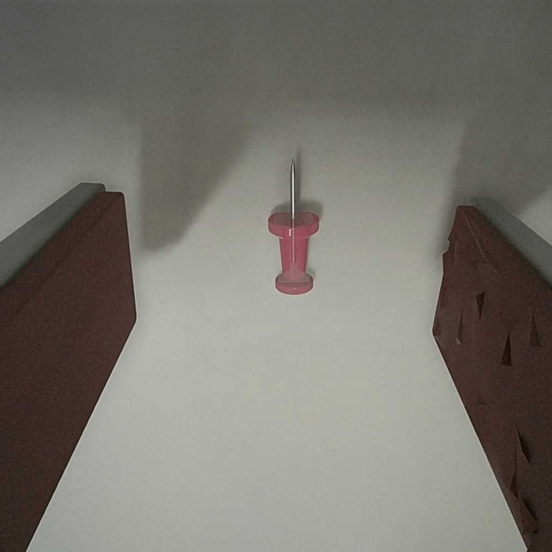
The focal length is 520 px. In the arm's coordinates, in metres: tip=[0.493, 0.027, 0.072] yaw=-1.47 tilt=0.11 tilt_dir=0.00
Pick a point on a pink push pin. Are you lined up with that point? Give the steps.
Pink push pin: pixel (289, 223)
Spot straight below the gripper: (283, 239)
Error right in the image ≈ 0.000 m
Error up in the image ≈ 0.003 m
Image right, in the arm's axes = (cos(yaw), sin(yaw)) = (cos(-1.47), sin(-1.47)) = (0.101, -0.995)
Image up, in the arm's axes = (-sin(yaw), cos(yaw)) = (0.995, 0.101)
Move = error right × image right + error up × image up = 0.000 × (0.101, -0.995) + 0.003 × (0.995, 0.101) = (0.003, 0.000) m
Target = tip + move = (0.493, 0.027) + (0.003, 0.000) = (0.496, 0.027) m
Length of the move = √(0.003² + 0.000²) = 0.003 m
Lined up (within 0.02 m)? 0.003 < 0.02, so yes
